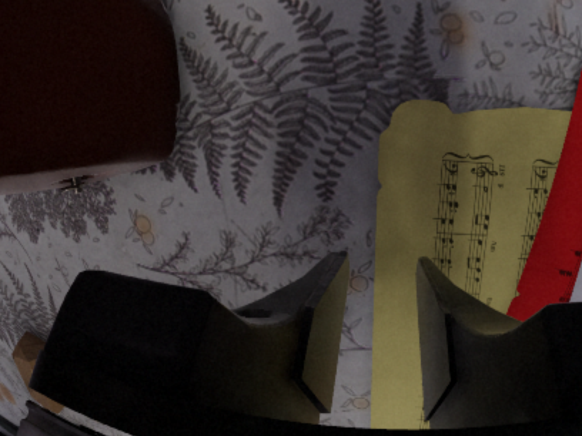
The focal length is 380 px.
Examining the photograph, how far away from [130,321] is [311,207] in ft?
0.431

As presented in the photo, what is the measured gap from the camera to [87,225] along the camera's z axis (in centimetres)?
20.8

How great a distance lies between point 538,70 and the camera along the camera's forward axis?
12.5 centimetres

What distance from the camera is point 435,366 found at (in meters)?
0.093

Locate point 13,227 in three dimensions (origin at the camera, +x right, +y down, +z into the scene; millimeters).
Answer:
(-209, 14, 234)

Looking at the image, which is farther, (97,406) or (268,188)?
(268,188)

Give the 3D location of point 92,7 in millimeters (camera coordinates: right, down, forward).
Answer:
(-82, -75, 119)

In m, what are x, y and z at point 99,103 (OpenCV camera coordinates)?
(-0.075, -0.040, 0.129)

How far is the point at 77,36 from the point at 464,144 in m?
0.159

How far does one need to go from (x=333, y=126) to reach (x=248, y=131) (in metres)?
0.038

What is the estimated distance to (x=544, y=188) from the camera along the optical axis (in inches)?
5.34

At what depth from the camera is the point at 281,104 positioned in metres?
0.159

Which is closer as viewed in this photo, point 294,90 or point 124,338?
point 124,338

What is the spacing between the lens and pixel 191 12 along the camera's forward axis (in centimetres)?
15.9

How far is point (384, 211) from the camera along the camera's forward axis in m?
0.157

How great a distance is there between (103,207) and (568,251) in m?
0.241

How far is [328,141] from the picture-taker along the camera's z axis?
0.517ft

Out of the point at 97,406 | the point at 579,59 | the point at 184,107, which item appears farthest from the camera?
the point at 184,107

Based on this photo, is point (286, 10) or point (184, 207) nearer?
point (286, 10)

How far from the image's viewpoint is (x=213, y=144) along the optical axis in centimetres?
17.2

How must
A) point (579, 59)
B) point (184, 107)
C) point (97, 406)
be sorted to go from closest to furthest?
point (97, 406)
point (579, 59)
point (184, 107)

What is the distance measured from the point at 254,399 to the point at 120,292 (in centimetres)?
2.7

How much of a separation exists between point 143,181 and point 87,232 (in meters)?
0.059
